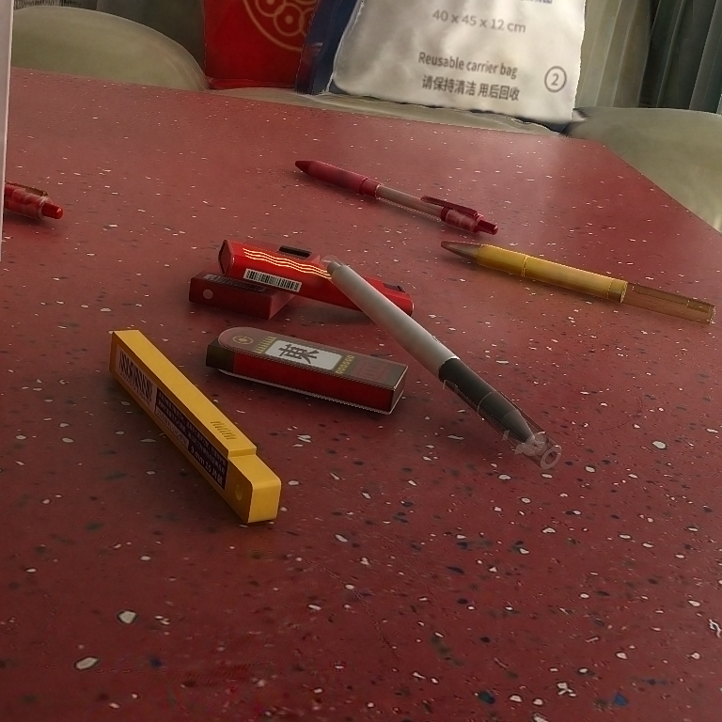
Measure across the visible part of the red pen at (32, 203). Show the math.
Actual size ~ 1.3 cm
Endpoints: (29, 217), (36, 188)
Size in the image = sqrt((36 - 29)**2 + (217 - 188)**2) = 30 px
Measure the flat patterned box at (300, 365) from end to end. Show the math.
Actual size ~ 6.7 cm
Endpoints: (210, 343), (403, 391)
Size in the image = sqrt((403 - 210)**2 + (391 - 343)**2) = 199 px
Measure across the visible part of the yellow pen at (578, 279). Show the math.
Actual size ~ 13.5 cm
Endpoints: (441, 244), (714, 315)
Size in the image = sqrt((714 - 441)**2 + (315 - 244)**2) = 282 px
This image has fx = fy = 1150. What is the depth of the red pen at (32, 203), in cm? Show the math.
Depth = focal length * actual size / size in the image = 1150 * 1.3 / 30 = 49.8 cm
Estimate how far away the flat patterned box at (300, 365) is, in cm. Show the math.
Depth = focal length * actual size / size in the image = 1150 * 6.7 / 199 = 38.7 cm
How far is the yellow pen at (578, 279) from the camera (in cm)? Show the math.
Depth = focal length * actual size / size in the image = 1150 * 13.5 / 282 = 55.1 cm
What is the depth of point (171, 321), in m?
0.43
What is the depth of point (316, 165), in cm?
68.3
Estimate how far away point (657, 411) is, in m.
0.43
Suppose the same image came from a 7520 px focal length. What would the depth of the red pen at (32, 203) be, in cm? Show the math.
Depth = focal length * actual size / size in the image = 7520 * 1.3 / 30 = 325.9 cm
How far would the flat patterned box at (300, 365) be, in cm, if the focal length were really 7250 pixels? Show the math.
Depth = focal length * actual size / size in the image = 7250 * 6.7 / 199 = 244.1 cm
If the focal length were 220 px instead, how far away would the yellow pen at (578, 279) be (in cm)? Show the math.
Depth = focal length * actual size / size in the image = 220 * 13.5 / 282 = 10.5 cm
